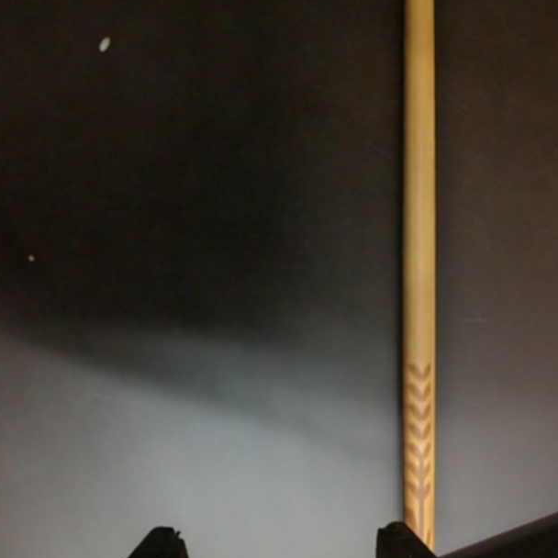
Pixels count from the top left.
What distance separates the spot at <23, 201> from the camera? 170 millimetres
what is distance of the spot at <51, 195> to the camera 170 millimetres
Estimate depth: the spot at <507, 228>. 170 millimetres
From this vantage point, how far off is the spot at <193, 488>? 171 millimetres
